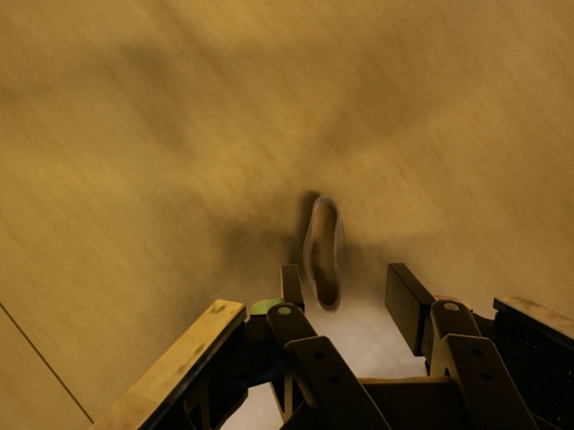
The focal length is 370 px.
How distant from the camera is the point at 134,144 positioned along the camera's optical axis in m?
0.184

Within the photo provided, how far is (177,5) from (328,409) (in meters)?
0.195

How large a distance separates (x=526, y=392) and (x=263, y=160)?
0.450ft

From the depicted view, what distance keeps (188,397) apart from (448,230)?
0.148m

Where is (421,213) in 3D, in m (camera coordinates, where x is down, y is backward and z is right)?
(-0.001, -0.187, 0.066)

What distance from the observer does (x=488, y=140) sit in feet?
0.625

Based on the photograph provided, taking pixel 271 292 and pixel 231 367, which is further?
pixel 271 292

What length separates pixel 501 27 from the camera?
195 millimetres

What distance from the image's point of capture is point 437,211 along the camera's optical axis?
0.187 metres

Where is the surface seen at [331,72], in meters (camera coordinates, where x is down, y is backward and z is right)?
(-0.072, -0.190, 0.022)

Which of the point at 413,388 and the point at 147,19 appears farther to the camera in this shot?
the point at 147,19

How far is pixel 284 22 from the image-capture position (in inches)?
7.52

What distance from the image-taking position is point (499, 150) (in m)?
0.190

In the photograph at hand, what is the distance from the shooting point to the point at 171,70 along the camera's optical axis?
18.7 cm

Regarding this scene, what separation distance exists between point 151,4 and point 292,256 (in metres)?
0.145

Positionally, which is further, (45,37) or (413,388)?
(45,37)

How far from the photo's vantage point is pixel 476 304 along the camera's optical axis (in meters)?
0.185
